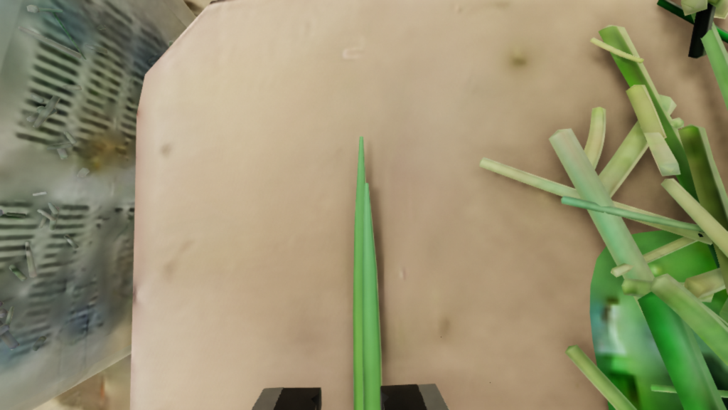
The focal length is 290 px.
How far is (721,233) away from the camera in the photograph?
0.226 feet

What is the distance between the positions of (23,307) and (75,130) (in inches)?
7.81

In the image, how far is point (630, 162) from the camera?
3.24 inches

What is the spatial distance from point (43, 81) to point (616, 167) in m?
0.45

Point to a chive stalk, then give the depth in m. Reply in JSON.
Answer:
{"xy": [366, 323], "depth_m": 0.098}

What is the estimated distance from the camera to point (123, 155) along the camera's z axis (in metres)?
0.39

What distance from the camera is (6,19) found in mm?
254

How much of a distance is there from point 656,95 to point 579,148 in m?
0.03

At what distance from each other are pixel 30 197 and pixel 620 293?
468 millimetres

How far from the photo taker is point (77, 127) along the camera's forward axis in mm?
326

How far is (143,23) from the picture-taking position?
14.61 inches

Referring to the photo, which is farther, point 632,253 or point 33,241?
point 33,241

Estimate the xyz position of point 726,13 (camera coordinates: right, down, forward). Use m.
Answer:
(0.106, -0.056, 0.086)

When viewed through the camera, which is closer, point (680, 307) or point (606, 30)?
point (680, 307)

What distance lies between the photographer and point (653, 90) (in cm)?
8.6

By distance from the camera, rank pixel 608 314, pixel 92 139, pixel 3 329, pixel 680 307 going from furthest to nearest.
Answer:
pixel 92 139, pixel 3 329, pixel 608 314, pixel 680 307

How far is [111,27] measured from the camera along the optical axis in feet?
1.10

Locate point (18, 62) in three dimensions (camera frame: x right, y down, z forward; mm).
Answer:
(-314, -130, 267)
